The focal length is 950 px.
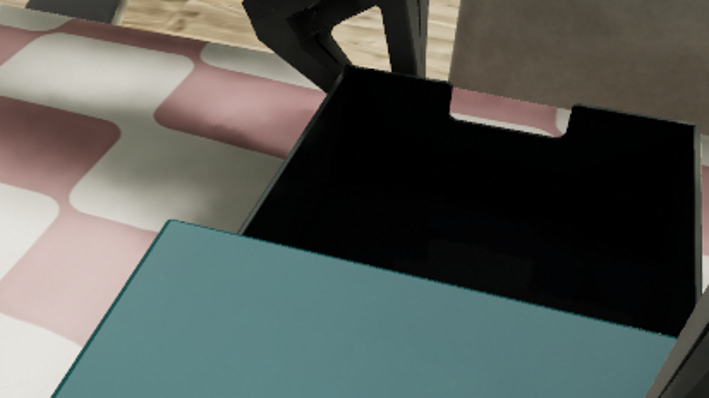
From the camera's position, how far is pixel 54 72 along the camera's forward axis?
462 mm

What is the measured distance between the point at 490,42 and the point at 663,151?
0.852ft

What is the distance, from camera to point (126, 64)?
1.556ft

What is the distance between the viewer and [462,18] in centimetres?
62.1

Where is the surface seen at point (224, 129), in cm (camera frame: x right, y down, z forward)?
(-6.0, -3.2, 43.0)

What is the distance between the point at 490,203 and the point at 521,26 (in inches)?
9.59

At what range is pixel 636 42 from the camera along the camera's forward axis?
0.591 meters

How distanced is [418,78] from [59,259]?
15.6cm

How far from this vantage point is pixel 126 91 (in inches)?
17.75

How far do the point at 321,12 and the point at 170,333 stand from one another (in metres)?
0.197

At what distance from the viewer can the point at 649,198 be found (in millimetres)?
382

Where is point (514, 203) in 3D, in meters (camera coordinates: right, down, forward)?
(0.061, 0.001, 0.393)

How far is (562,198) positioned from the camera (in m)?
0.392

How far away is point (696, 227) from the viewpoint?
0.310 meters

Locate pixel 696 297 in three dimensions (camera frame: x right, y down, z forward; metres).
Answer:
(0.091, 0.027, 0.282)

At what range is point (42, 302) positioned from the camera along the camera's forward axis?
32.3cm
